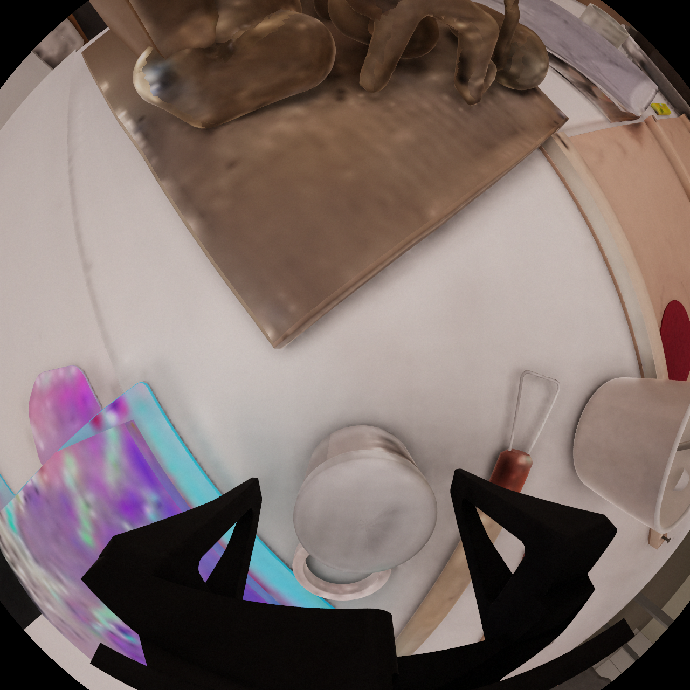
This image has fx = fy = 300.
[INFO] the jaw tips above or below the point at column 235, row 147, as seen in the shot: below
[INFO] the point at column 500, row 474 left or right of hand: right
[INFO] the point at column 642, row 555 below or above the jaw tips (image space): below
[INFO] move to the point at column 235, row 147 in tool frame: left 6.7 centimeters / up 16.7 centimeters / forward 5.3 centimeters
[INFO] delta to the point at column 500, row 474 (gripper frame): right 8.6 centimeters / down 1.8 centimeters / forward 2.1 centimeters
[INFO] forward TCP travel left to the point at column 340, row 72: 6.8 centimeters
